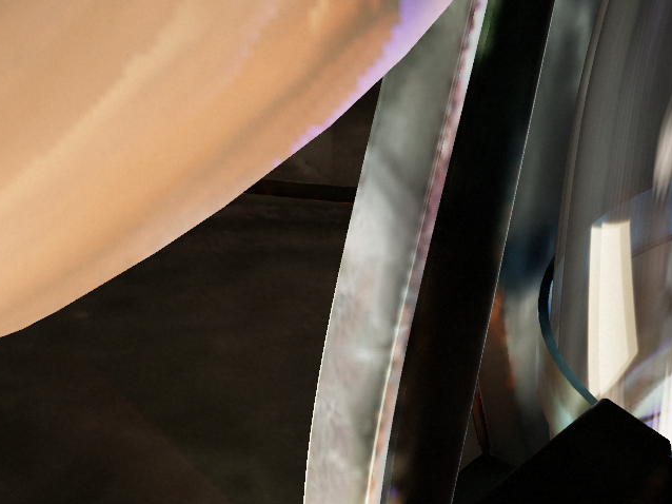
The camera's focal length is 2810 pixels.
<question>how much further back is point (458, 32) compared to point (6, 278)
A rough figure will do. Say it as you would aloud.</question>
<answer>sixteen centimetres</answer>
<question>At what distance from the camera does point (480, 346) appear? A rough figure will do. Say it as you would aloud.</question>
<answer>forty-seven centimetres</answer>
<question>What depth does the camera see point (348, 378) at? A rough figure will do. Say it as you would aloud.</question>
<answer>forty-seven centimetres</answer>
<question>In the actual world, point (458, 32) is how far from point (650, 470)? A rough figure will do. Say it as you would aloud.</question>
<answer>ten centimetres</answer>
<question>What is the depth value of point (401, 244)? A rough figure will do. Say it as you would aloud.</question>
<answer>forty-six centimetres</answer>
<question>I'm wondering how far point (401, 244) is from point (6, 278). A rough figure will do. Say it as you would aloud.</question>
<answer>seventeen centimetres</answer>
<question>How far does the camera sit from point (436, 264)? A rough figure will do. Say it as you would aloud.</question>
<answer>forty-six centimetres</answer>
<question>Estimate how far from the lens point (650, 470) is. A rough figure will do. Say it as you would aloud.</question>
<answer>fifty centimetres</answer>
